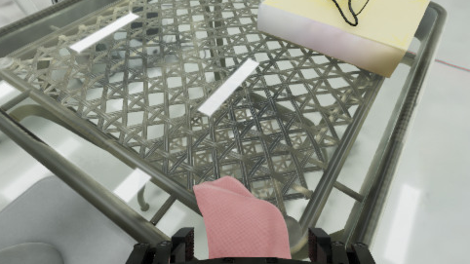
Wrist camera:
Straight-line range from the fingertips to pixel (385, 35): 33.3 cm.
The distance between the lens and the black framed eyeglasses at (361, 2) is 31.8 cm.
To point right at the pale yellow book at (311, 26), I need to shift 8.9 cm right and 25.0 cm up.
With respect to the fingers, the black framed eyeglasses are located on the right.
Of pixel (215, 193) and pixel (255, 212), the one the claw is nearest to is pixel (255, 212).
In the gripper frame, the vertical correction needed to align with the black framed eyeglasses is 27.5 cm up.
